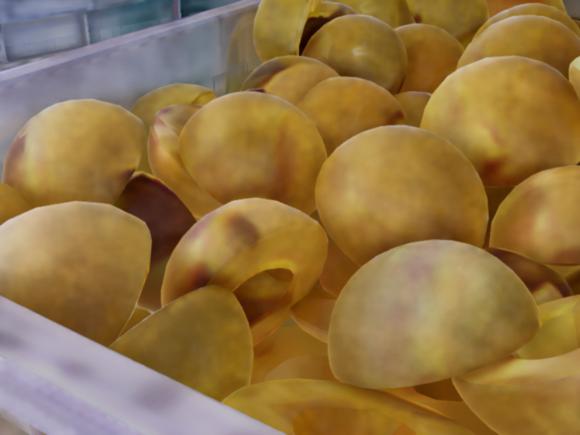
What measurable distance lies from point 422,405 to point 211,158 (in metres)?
0.116

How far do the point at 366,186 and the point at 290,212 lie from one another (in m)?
0.030

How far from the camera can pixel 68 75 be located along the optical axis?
0.306m

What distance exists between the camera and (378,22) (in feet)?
1.190

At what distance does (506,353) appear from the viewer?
17.3 centimetres

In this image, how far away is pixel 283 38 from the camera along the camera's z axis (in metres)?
0.366

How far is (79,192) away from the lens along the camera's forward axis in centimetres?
24.4

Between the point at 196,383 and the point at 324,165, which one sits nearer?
the point at 196,383

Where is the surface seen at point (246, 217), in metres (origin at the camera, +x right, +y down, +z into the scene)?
(-0.013, 0.000, 0.200)

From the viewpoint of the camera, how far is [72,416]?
12.0 cm

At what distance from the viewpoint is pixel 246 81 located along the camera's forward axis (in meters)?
0.340

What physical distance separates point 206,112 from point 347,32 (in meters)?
0.130

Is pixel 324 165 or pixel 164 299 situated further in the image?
pixel 324 165

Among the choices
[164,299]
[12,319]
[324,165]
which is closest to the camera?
[12,319]

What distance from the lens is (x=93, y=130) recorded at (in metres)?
0.249

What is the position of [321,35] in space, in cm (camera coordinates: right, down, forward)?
(1.7, -9.9, 36.2)

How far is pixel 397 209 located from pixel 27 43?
1.135ft
